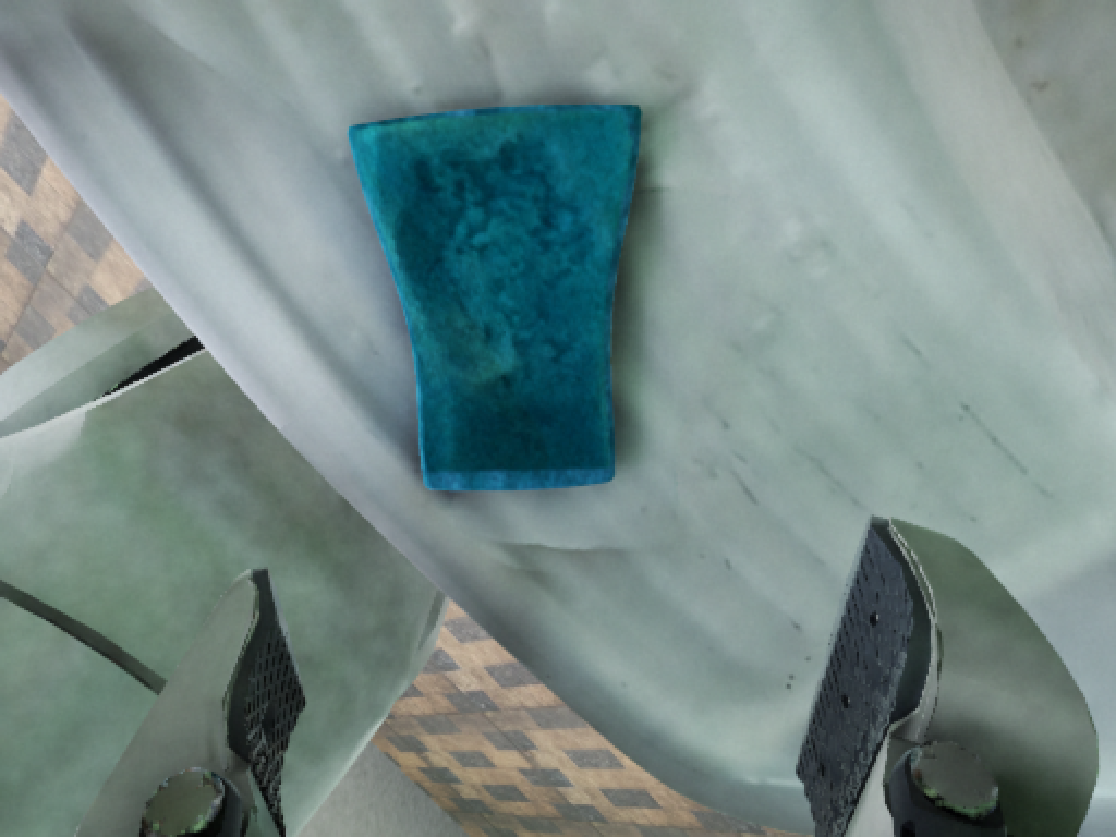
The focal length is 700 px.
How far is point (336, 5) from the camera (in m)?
0.194
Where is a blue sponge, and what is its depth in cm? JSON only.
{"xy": [546, 238], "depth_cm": 20.0}
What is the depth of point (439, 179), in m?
0.194
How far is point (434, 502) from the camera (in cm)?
24.8
